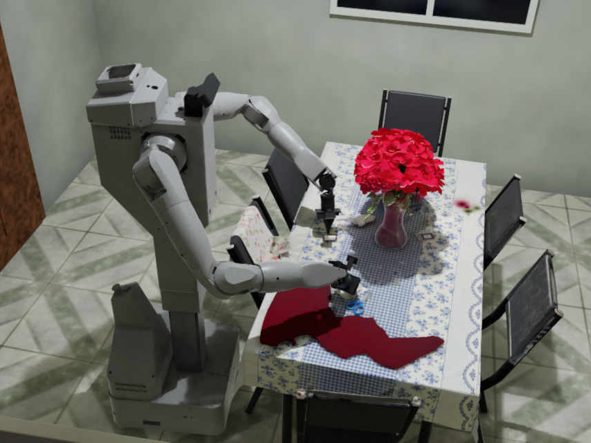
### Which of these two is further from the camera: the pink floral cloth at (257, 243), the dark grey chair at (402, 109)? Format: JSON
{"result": "dark grey chair"}

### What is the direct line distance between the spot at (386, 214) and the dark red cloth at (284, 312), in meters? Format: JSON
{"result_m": 0.62}

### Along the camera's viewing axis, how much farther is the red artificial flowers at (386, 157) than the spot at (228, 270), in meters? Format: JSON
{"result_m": 0.47}

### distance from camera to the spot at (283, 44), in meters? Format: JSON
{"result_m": 4.52}

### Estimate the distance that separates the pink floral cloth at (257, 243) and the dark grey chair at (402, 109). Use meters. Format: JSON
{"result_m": 1.38}

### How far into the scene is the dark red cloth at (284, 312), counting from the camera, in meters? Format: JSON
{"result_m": 2.55}

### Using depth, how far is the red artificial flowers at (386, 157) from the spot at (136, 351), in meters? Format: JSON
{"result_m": 1.32}

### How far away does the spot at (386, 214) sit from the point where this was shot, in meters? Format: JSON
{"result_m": 2.85}

